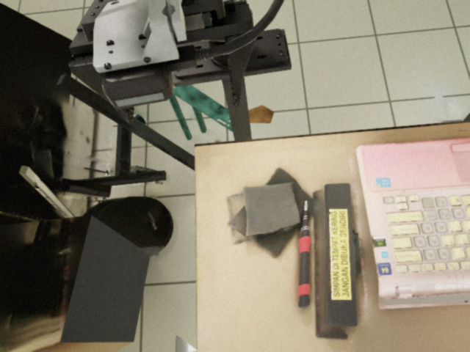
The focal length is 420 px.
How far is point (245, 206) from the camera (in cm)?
63.6
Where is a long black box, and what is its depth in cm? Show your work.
Location: (339, 229)
Edges: (342, 183), (343, 326)
Span in pixels = √((343 - 342)² + (326 - 183)²) = 143 px
Real span ≈ 20.4 cm
Depth = focal length × real span / span in pixels = 420 × 20.4 / 143 = 59.9 cm
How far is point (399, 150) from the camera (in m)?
0.656
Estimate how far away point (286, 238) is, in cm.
63.3
